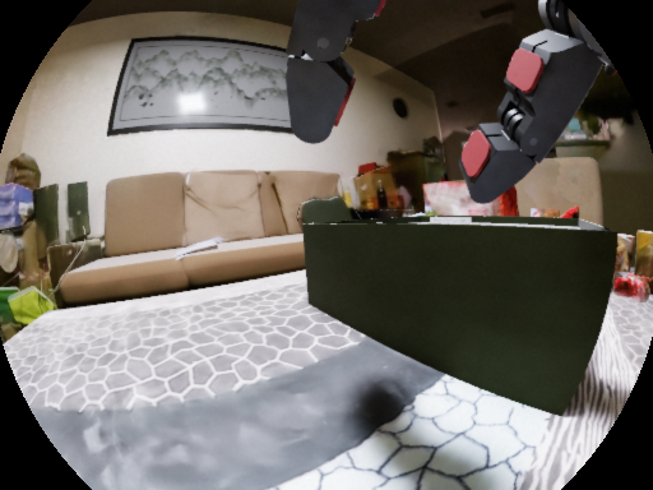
| the tan carton at 384,194 rearward offset from the dark green box at 411,283 (centimeters) | 183.0 |
| the point at 327,283 rearward offset from the point at 439,460 (centimeters) | 21.2 |
| the point at 75,194 rearward offset from the point at 283,461 (centimeters) | 75.5 |
| the point at 181,158 rearward offset from the point at 213,345 (centimeters) | 124.6 |
| the point at 267,135 distance to camera (centimeters) | 182.8 |
| measured distance the tan carton at 384,194 to the dark green box at 411,283 (centimeters) | 194.5 |
| the point at 213,345 / the point at 267,135 distance (centimeters) | 196.3 |
